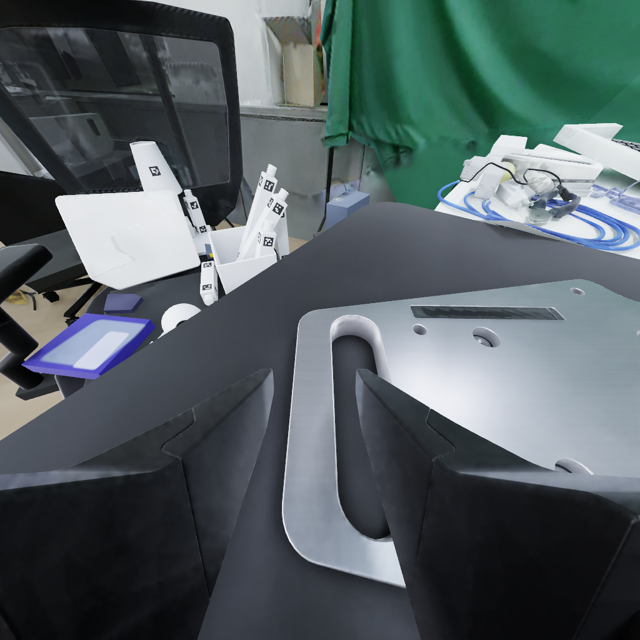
(1) what is distance of the light purple cable coil near (621,199) to the camera
Solution: Approximately 15.9 inches.
(2) What's the distance from my viewpoint to the blue cable coil near (613,222)?
Solution: Approximately 13.9 inches.
(3) Distance, the blue cable coil near (613,222) to the cutters near (541,214)?
Solution: Approximately 4.2 inches.
(4) I'd like to know the distance between the point at (521,31) and the light purple cable coil near (621,199).
Solution: Approximately 27.8 inches.
(5) Which one is closer to the lens, the cutters near (541,214) or the point at (542,15), in this image?
Solution: The cutters near (541,214).
(6) Please compare the point at (521,31) and the point at (299,597) and say which is nearer to the camera.
Solution: The point at (299,597).
(7) If you stretched a string from the point at (542,15) straight to the point at (60,165), how long would it be?
Solution: Approximately 55.3 inches.
(8) How far back from the lens is the point at (294,419)?
Solution: Approximately 4.0 inches.
